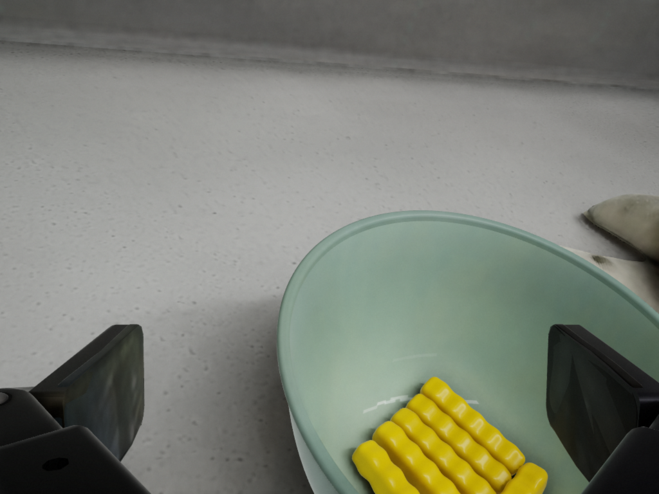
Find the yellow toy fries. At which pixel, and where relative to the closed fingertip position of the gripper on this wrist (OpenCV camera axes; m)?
(474, 428), offset (0.060, 0.055, 0.124)

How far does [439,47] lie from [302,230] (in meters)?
0.34

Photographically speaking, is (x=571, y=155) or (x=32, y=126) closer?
(x=32, y=126)

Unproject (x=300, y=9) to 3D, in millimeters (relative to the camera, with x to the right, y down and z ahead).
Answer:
(-26, -212, 541)

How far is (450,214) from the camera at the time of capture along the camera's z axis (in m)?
0.27

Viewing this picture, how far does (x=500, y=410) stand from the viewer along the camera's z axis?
28.5 centimetres

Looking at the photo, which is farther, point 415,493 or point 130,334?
point 415,493

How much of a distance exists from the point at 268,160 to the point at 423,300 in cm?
18.9

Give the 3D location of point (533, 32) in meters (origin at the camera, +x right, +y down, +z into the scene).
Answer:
(0.218, -0.229, 0.648)

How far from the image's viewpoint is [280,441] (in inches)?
10.40

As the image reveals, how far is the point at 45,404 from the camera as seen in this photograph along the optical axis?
0.297ft

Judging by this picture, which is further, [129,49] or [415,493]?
[129,49]

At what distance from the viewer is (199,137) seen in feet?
1.41

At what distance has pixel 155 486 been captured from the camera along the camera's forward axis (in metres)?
0.24

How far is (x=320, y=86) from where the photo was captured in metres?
0.54

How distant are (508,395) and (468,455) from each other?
0.135 ft

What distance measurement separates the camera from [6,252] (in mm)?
307

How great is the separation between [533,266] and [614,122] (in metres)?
0.45
